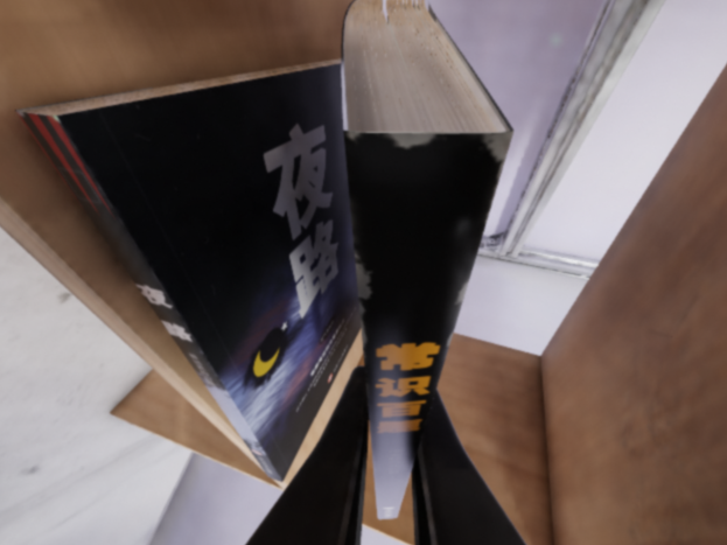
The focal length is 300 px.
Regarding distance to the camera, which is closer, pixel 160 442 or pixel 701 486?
pixel 701 486

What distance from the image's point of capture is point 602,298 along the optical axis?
210 mm

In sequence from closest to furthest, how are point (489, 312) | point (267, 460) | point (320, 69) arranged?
point (320, 69), point (267, 460), point (489, 312)

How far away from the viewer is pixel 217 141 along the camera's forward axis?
0.303 feet

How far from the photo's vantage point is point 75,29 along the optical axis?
68 millimetres

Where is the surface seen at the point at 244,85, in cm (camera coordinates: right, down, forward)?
(-3.6, -5.9, 9.5)

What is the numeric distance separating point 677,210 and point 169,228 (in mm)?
237

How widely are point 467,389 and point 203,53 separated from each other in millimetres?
330

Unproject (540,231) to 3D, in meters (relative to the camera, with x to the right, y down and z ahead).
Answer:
(0.295, -0.068, 0.452)

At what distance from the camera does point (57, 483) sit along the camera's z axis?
308 mm

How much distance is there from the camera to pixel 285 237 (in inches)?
5.34

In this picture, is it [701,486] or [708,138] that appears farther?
[708,138]

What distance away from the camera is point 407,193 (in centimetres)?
2.1

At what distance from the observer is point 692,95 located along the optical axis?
0.712 ft

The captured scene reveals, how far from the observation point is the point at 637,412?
152mm

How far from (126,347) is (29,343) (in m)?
0.074

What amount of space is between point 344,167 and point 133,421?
1.072 ft
